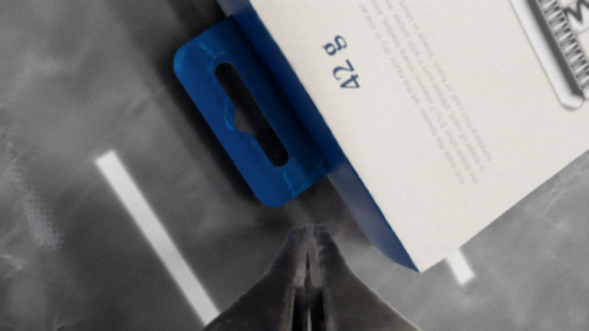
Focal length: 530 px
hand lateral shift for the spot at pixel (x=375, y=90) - Right by 16 mm.
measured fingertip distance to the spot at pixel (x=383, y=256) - 38 mm.
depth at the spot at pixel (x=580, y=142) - 146 mm.
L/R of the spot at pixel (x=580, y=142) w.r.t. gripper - Right.
